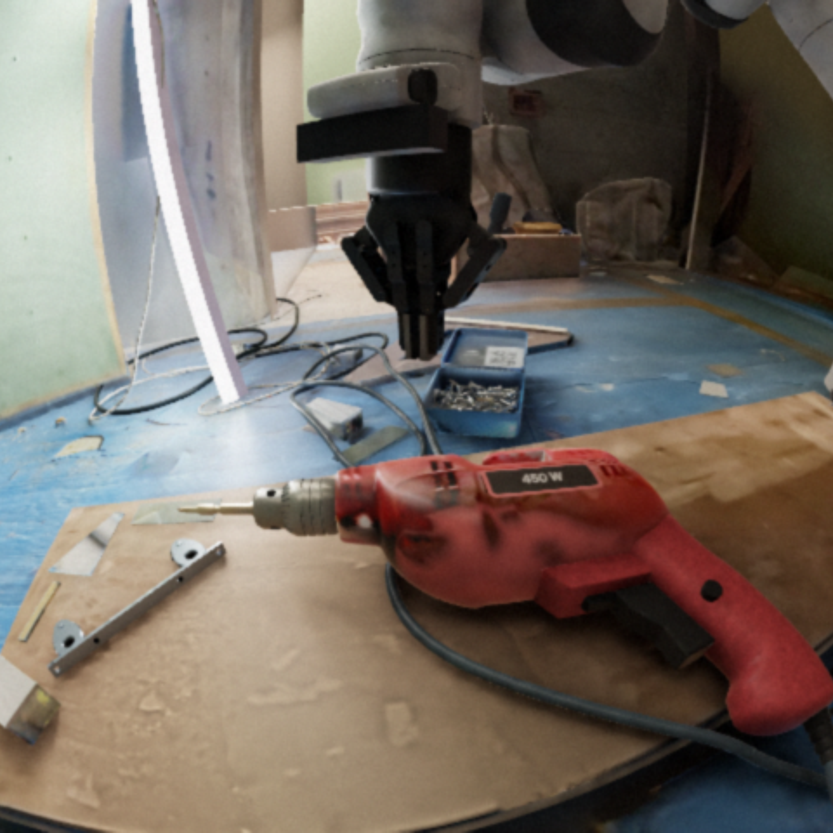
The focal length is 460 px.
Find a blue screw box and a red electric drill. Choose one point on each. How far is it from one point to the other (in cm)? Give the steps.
Blue screw box: pixel (488, 353), depth ≈ 52.3 cm
Red electric drill: pixel (601, 516), depth ≈ 19.7 cm
Difference in the image plane ≈ 12.2 cm
Depth difference = 52.3 - 19.7 = 32.6 cm
Distance = √(difference in the image plane² + depth difference²) = √(12.2² + 32.6²) = 34.8 cm
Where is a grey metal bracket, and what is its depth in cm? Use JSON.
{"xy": [177, 550], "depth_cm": 23.7}
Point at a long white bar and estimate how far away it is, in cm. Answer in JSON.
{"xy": [217, 347], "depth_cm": 46.2}
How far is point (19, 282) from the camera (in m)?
0.39
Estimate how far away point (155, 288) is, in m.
0.69
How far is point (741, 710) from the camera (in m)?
0.13
